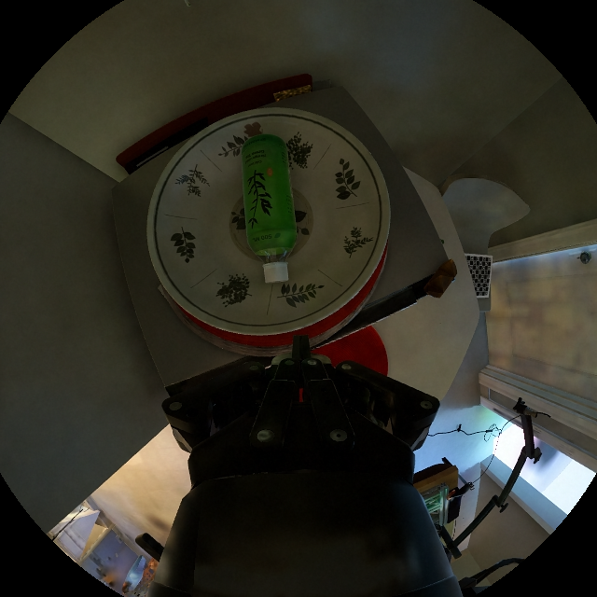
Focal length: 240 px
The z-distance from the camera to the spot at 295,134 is 30.6 cm.
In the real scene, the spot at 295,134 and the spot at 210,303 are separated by 28.0 cm, point to point.
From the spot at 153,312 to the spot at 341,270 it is 31.5 cm.
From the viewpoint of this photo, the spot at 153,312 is 35.7 cm away.
